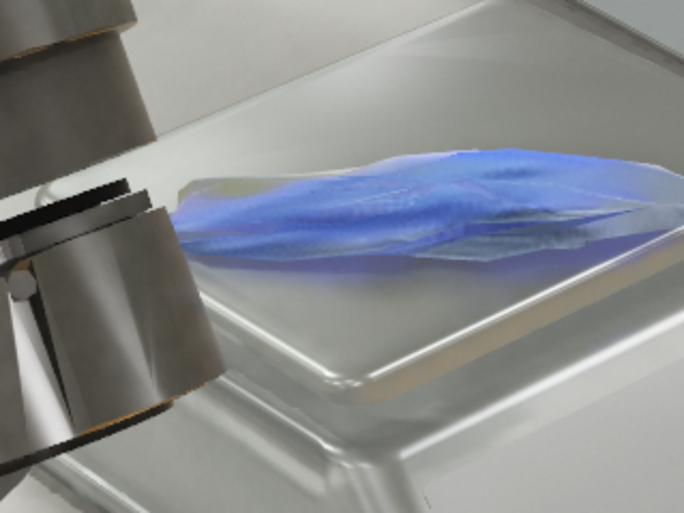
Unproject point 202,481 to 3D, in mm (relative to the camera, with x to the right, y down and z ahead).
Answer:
(-48, 78, 1334)

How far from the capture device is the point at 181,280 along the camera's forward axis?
0.659 metres

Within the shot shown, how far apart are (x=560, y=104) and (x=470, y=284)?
0.127m

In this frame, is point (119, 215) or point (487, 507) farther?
point (487, 507)

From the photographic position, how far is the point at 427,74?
1423 millimetres

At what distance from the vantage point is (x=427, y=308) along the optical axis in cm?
128.0

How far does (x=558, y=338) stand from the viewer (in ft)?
4.317

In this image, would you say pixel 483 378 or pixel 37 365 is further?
pixel 483 378

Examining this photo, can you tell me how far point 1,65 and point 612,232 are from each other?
680 mm

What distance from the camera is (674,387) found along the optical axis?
1.318m

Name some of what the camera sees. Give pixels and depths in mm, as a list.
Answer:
- crumpled blue sheet (228,215): 1319 mm

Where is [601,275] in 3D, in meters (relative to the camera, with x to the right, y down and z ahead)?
(0.087, 0.006, 1.300)

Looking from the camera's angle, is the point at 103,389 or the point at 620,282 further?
the point at 620,282

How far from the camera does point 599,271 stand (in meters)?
1.300

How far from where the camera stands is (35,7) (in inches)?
25.08

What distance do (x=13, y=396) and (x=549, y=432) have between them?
67.0cm

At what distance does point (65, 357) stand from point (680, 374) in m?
0.703

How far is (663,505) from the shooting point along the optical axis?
1301 mm
